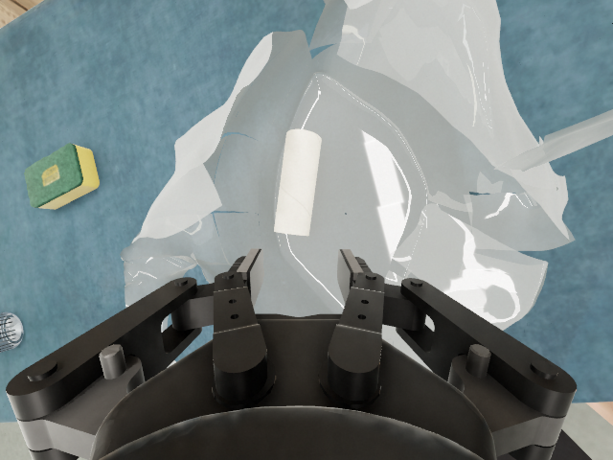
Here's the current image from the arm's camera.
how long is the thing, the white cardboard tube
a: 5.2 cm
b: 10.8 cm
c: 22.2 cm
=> b
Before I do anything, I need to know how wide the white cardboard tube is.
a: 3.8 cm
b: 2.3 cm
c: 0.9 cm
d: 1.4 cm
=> a
